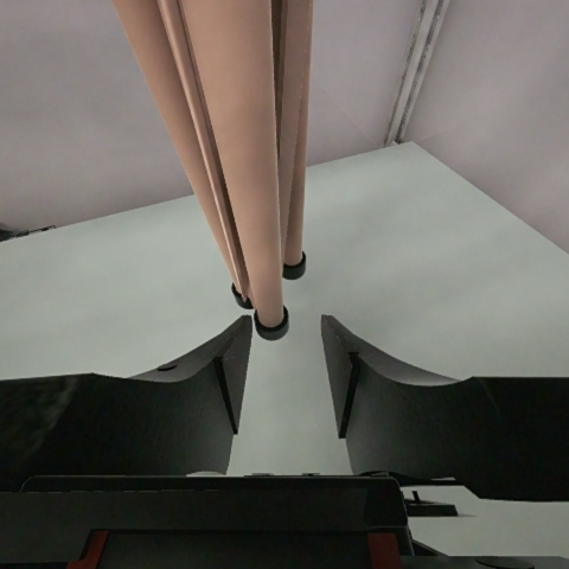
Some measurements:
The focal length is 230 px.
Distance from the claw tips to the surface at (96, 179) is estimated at forty-three centimetres.
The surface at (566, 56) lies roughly thirty-nine centimetres from the fingertips.
